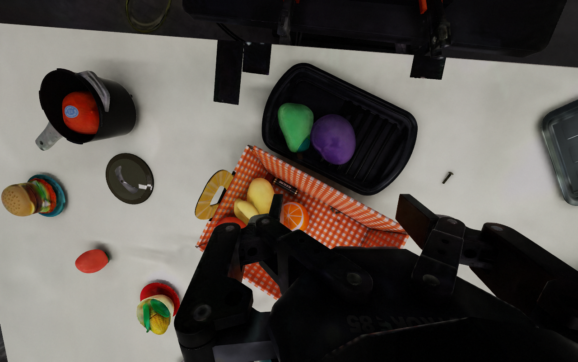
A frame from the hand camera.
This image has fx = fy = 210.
Please tell me the depth of the toy hamburger located at (x=24, y=200) as seen from the camera. A rough figure will do. Answer in a sentence. Answer: The z-distance from the camera to the toy hamburger located at (x=24, y=200) is 17 in.
Can you measure the toy corn located at (x=158, y=309) to the black saucepan located at (x=107, y=103)? A rough figure will do. Answer in a sentence. Answer: The distance from the toy corn located at (x=158, y=309) to the black saucepan located at (x=107, y=103) is 17 in.
Based on this photo, what's the distance between the toy hamburger located at (x=24, y=200) and the purple fruit located at (x=330, y=129)? A rough figure will do. Answer in a sentence. Answer: distance from the toy hamburger located at (x=24, y=200) to the purple fruit located at (x=330, y=129) is roughly 24 in
dist the green pear located at (x=293, y=124) to the red fruit located at (x=99, y=259)? A rough figure will do. Answer in a sentence. Answer: As the crow flies, the green pear located at (x=293, y=124) to the red fruit located at (x=99, y=259) is 20 in.
Between the round pot lid located at (x=138, y=182) and the red burger filling located at (x=53, y=196), what's the distance? A rough figure will do. Answer in a sentence. Answer: As the crow flies, the round pot lid located at (x=138, y=182) to the red burger filling located at (x=53, y=196) is 8 in.
What is the depth value of the toy corn located at (x=158, y=309)? A rough figure will do. Answer in a sentence. Answer: From the lens, the toy corn located at (x=158, y=309) is about 18 in away.
For this image, determine the depth of the green pear located at (x=293, y=124). A rough figure will do. Answer in a sentence. Answer: From where the picture was taken, the green pear located at (x=293, y=124) is about 13 in away.
